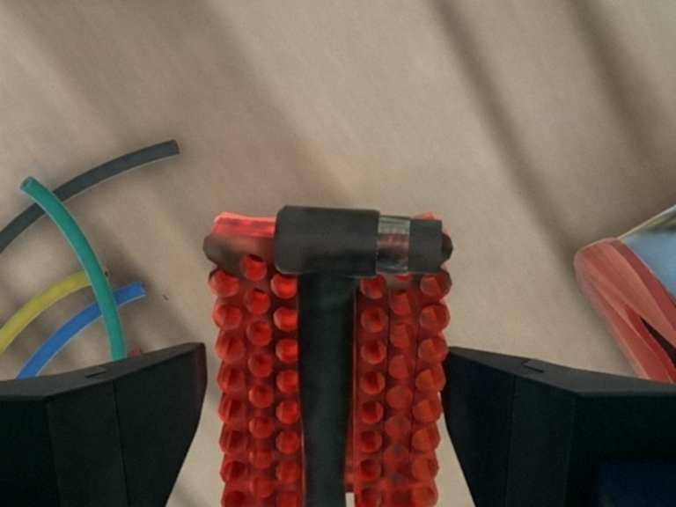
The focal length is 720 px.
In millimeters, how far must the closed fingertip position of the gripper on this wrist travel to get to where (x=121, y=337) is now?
74

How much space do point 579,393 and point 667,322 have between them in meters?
0.064

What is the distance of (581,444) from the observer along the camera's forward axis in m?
0.094

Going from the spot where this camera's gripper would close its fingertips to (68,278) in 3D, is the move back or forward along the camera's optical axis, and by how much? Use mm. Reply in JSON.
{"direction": "forward", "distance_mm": 44}

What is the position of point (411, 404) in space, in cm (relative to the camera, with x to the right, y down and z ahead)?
(1.6, 3.2, 15.4)

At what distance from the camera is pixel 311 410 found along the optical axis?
14.7 centimetres

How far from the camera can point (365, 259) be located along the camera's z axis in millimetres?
131

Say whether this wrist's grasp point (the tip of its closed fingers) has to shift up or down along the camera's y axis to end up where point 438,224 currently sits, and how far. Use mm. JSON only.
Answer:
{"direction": "up", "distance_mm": 30}

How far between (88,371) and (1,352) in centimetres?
10.9

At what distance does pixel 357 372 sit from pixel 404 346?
0.038 ft

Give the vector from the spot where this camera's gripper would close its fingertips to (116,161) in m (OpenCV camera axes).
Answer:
(-0.057, -0.050, 0.034)

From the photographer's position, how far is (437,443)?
157mm

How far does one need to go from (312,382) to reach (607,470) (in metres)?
0.065

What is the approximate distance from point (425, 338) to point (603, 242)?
5.6 centimetres

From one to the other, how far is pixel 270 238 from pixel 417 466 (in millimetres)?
65

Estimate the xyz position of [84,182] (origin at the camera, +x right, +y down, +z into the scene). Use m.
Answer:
(-0.070, -0.020, 0.200)

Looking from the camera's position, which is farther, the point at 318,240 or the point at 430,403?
the point at 430,403

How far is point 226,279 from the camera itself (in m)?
0.155

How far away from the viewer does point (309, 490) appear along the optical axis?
0.519 ft

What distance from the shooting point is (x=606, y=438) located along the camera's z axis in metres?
0.094

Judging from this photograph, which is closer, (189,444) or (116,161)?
(189,444)

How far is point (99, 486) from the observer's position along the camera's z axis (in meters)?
0.108

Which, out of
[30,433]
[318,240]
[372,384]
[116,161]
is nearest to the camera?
[30,433]

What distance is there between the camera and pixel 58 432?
9.5 cm

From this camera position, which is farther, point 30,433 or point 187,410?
point 187,410

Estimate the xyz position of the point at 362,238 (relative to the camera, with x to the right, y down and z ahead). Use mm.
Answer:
(4, -3, 130)

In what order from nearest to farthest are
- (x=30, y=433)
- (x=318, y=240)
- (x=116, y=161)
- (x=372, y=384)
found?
1. (x=30, y=433)
2. (x=318, y=240)
3. (x=372, y=384)
4. (x=116, y=161)
